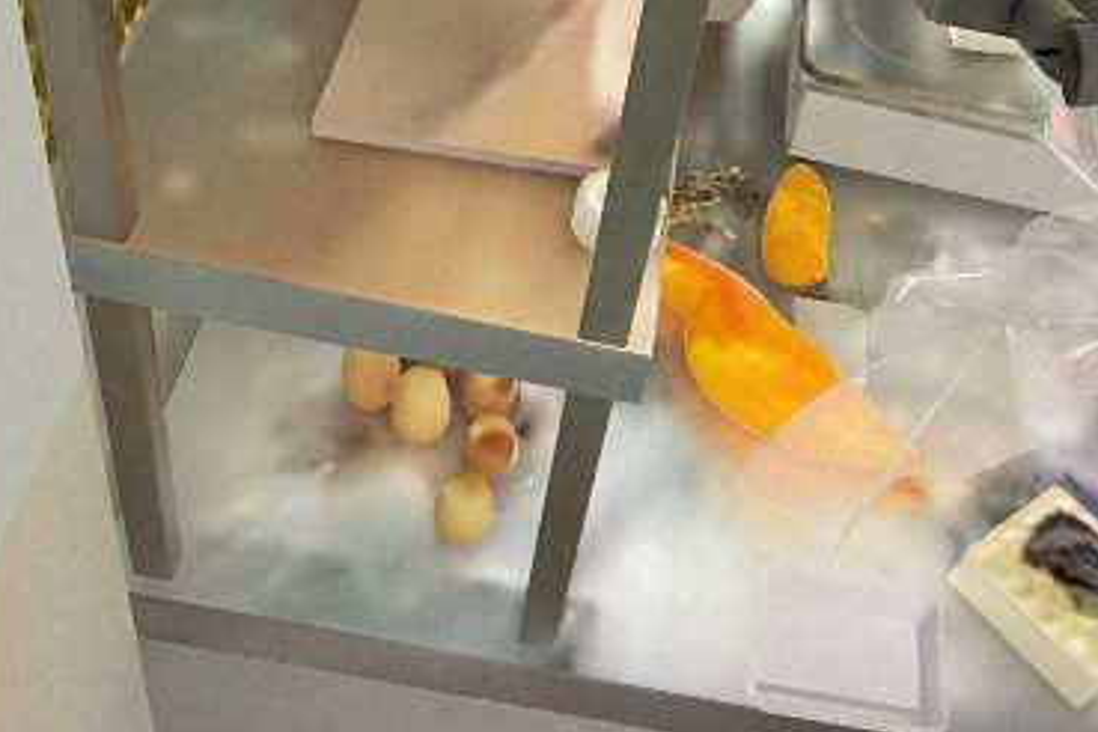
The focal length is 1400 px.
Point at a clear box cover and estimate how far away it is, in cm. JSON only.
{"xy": [807, 659], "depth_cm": 97.6}
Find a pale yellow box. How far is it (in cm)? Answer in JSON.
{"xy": [1066, 632], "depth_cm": 99.5}
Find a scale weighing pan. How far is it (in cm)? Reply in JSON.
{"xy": [855, 16], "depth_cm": 130.5}
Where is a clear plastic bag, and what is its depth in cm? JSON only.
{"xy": [798, 495], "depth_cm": 101.3}
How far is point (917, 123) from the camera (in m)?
1.265
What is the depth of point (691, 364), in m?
1.096
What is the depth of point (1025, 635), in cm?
100.6
